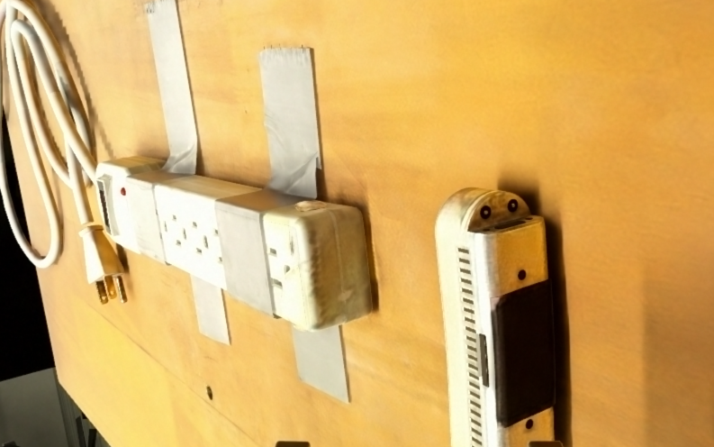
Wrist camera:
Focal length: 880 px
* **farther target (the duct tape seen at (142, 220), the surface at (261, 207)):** duct tape seen at (142, 220)
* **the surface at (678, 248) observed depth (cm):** 20.2
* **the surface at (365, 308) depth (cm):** 33.1
